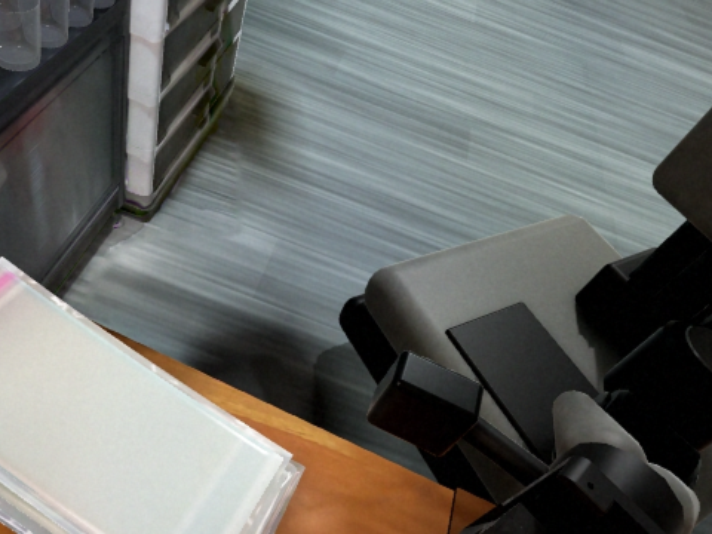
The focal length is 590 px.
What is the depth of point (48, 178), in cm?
70.3
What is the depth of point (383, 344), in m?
0.86
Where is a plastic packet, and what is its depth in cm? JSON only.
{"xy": [147, 451], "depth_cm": 30.1}
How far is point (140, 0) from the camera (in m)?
0.74
